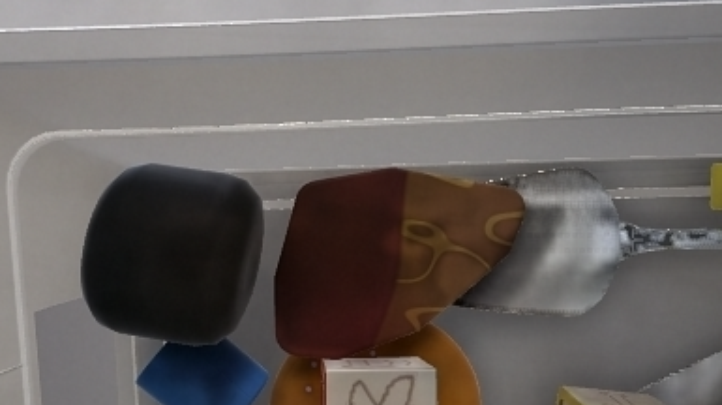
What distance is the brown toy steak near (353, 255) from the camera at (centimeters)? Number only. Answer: 21.3
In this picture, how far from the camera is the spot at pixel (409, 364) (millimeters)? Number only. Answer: 196
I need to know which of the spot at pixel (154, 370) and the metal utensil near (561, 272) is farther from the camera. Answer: metal utensil near (561, 272)
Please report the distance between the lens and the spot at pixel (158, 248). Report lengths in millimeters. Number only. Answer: 176
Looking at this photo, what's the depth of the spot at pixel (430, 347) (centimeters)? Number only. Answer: 21.8
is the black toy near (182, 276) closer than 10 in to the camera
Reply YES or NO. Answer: YES.
